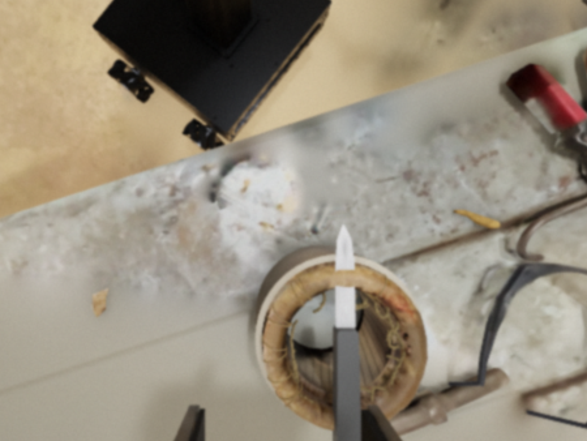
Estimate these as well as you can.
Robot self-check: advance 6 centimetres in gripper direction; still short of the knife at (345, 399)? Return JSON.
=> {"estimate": true}
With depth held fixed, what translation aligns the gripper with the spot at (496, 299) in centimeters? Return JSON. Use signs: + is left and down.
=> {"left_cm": -22.7, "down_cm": 0.0}
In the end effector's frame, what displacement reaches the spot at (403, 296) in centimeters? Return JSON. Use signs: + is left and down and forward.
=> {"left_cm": -10.1, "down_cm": -2.3, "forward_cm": 10.2}
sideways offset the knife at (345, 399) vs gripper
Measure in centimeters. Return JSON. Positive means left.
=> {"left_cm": -5.3}
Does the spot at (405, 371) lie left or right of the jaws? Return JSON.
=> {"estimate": "right"}
